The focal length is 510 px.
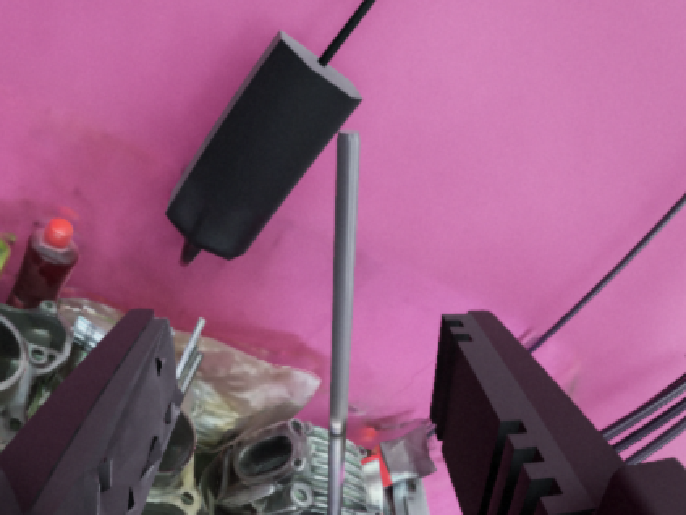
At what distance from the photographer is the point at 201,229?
0.304 m

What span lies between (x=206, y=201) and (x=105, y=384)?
26.1 centimetres

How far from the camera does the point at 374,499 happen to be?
0.349 m

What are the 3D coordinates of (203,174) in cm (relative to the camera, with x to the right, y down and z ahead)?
(-8.3, -5.0, 29.3)

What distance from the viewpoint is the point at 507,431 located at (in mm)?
43

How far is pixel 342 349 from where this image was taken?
12.1 cm

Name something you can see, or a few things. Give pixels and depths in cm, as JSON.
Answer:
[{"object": "red capped bottle", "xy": [31, 287], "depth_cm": 32.0}, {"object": "black rectangular box", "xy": [288, 99], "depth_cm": 26.7}, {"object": "grey rod", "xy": [348, 140], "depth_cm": 9.8}]

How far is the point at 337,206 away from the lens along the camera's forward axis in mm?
105

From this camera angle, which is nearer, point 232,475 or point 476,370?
point 476,370

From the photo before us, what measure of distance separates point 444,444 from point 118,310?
0.384 meters

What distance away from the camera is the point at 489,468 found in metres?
0.044

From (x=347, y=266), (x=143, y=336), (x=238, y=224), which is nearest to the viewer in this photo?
(x=143, y=336)

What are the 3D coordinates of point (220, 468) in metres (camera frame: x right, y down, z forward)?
(-0.090, 0.155, 0.348)

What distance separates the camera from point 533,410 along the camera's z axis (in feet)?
0.144

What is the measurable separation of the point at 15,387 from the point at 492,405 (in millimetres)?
301

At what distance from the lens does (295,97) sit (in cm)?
26.8

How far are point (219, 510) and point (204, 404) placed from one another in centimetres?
9.7

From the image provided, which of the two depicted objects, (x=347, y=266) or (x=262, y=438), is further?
(x=262, y=438)
